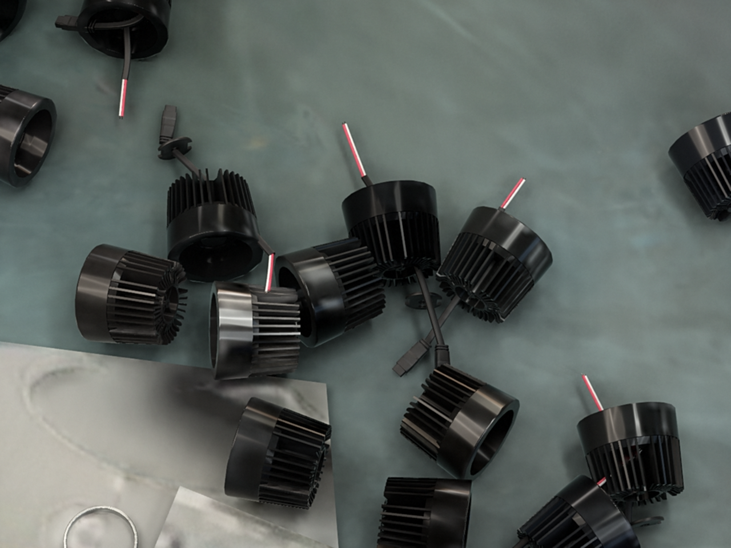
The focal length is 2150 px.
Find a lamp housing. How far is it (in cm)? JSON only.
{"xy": [484, 265], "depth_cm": 131.8}
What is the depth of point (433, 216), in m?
1.37
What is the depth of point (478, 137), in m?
1.42
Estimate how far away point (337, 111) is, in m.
1.42
